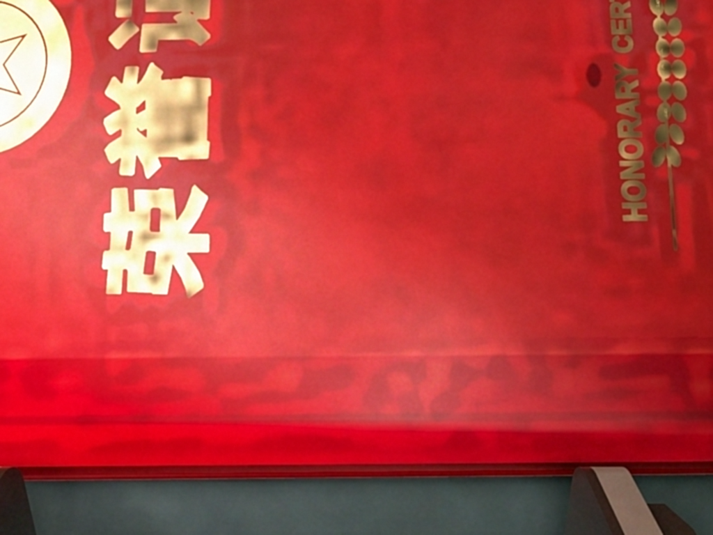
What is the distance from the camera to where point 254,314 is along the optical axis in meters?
0.13

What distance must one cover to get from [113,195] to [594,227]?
0.295ft

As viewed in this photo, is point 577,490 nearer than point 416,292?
Yes

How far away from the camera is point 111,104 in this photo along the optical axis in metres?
0.14

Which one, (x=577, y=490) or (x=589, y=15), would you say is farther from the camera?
(x=589, y=15)

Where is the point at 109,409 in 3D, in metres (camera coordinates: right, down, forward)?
(-0.044, 0.025, 0.127)

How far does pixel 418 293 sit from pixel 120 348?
0.180 feet

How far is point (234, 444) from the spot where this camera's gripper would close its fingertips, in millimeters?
16

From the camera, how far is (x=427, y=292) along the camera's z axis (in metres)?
0.13

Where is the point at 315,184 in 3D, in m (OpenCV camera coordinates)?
(-0.008, -0.015, 0.133)

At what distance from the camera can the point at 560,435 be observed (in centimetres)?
12.6

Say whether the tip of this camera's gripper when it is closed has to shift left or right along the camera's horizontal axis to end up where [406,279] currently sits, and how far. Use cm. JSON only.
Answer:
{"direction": "right", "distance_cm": 1.8}

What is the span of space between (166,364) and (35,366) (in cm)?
2.4

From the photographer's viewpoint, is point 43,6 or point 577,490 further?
point 43,6

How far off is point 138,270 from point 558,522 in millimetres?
91

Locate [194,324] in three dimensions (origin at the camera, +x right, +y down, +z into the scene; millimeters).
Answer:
(-29, 10, 129)

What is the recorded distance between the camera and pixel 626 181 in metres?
0.13

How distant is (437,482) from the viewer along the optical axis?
133 millimetres

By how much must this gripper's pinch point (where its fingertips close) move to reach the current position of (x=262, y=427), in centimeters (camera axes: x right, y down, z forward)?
(-0.7, -0.8, 0.8)

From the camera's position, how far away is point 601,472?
10.5 centimetres

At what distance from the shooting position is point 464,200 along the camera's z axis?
0.13 meters

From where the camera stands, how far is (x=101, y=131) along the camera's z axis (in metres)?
0.14

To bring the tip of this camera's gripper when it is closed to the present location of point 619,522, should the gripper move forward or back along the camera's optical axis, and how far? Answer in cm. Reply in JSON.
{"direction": "back", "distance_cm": 2.3}

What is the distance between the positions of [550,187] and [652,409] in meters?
0.04

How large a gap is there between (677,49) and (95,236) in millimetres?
116
